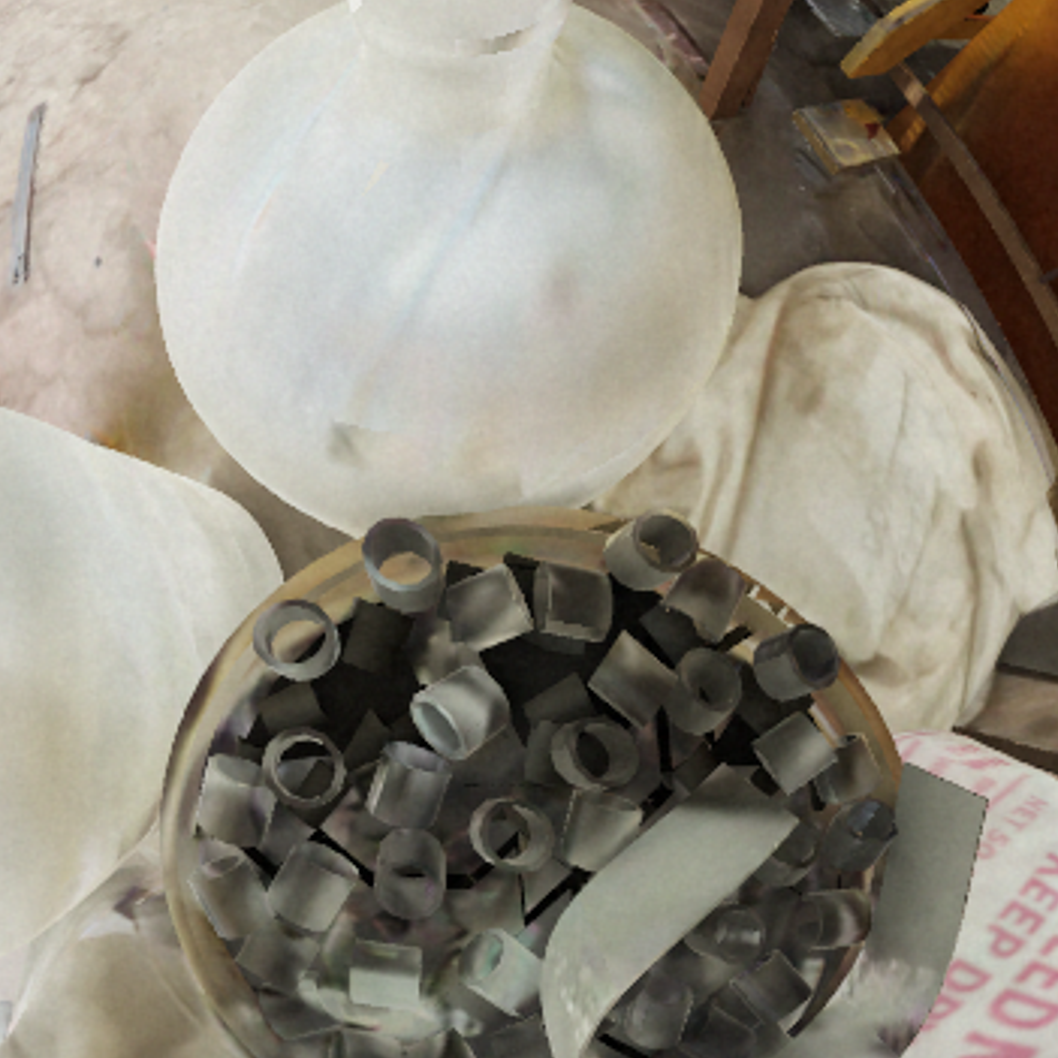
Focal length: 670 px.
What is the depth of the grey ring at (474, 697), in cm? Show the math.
Physical span ≈ 2.6 cm
Opposite edges: (441, 678), (482, 746)
Span in the image = √((482 − 441)² + (746 − 678)²) = 79 px
Depth = focal length × physical span / span in the image = 670 × 2.6 / 79 = 22.1 cm
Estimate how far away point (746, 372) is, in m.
0.603
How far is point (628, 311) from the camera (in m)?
0.212
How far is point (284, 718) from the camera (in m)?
0.220
